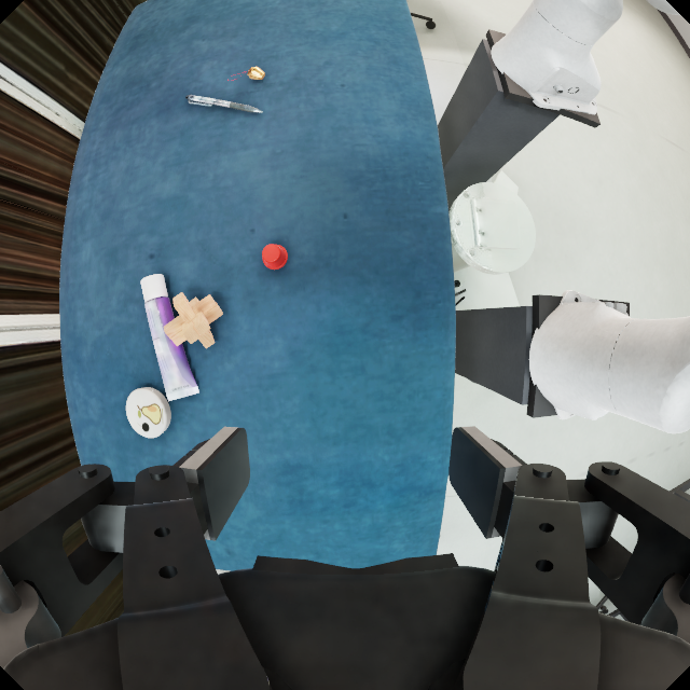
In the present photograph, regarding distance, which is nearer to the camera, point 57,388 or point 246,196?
point 246,196

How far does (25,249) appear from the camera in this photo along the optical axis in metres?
0.42

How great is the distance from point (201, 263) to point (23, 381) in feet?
1.56

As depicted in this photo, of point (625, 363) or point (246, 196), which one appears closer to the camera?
point (625, 363)

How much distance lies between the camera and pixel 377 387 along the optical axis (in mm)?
403

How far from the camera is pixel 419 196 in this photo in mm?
384

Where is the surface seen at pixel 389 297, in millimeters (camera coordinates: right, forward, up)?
(55, 394, 59)

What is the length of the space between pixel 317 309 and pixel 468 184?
67.5cm

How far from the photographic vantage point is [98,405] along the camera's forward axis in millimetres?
400

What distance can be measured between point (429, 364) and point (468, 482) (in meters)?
0.32

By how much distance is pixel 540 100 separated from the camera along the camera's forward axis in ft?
1.15

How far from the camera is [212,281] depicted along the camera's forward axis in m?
0.39

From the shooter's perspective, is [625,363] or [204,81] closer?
[625,363]

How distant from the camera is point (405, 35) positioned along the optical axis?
0.36 metres

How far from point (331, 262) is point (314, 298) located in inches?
1.92

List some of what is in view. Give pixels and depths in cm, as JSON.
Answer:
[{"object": "light wooden cross-shaped puzzle", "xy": [190, 327], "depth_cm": 33.5}, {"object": "small red cup", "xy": [271, 254], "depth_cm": 36.3}, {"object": "white round disc", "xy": [141, 411], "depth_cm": 38.2}]

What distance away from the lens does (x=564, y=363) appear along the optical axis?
12.91 inches

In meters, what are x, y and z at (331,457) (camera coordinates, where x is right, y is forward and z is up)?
(-0.018, 0.409, -0.148)
